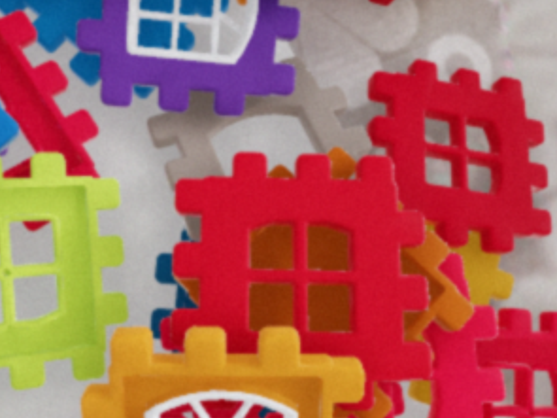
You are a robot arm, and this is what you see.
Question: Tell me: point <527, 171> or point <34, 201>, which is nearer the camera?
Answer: Point <34, 201>

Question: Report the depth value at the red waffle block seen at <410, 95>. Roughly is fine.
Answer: 7 inches

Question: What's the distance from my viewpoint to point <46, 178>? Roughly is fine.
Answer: 5 inches

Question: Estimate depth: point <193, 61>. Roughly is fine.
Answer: 6 inches

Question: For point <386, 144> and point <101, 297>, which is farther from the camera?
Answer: Point <386, 144>

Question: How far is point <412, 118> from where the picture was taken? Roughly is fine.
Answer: 7 inches

